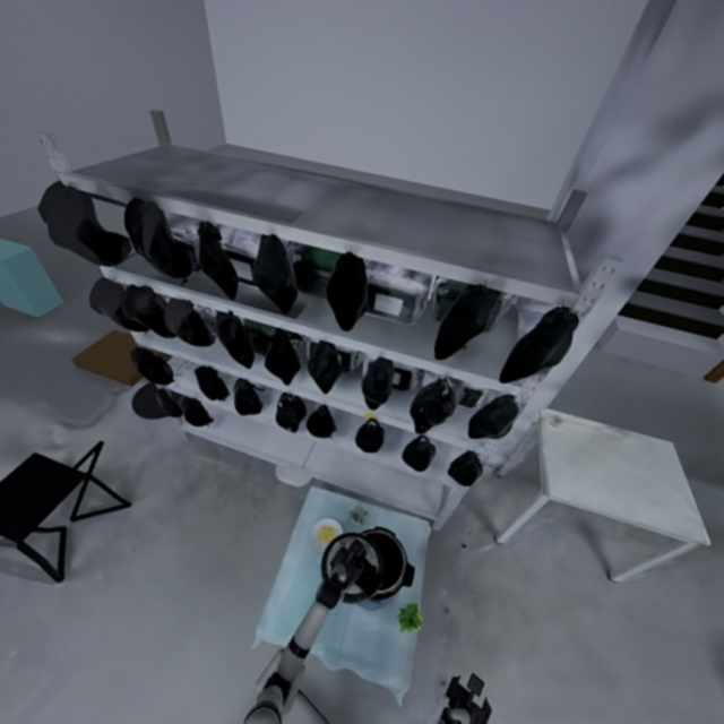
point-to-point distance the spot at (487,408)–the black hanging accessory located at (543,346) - 0.40 meters
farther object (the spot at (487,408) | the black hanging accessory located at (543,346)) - the spot at (487,408)
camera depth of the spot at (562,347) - 1.10 meters
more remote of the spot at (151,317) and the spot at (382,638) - the spot at (151,317)
